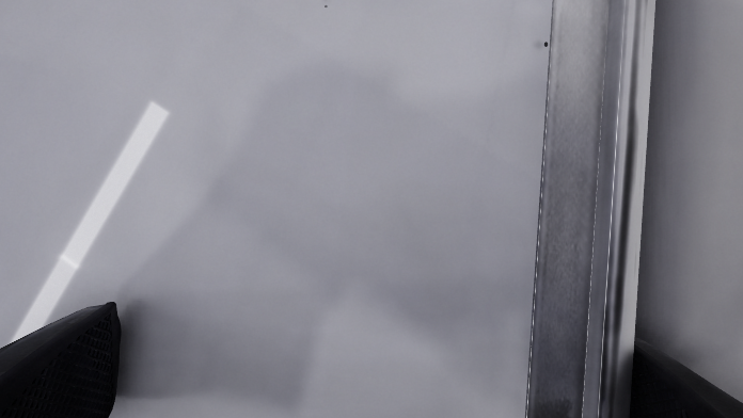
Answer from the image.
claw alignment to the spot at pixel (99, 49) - 6 cm left, 6 cm up
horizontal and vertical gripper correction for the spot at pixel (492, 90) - 2 cm right, 6 cm up
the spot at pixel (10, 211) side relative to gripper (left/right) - left
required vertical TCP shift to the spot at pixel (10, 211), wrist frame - 3 cm up
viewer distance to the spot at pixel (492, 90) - 11 cm
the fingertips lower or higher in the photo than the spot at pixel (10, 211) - lower
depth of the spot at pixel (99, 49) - 12 cm
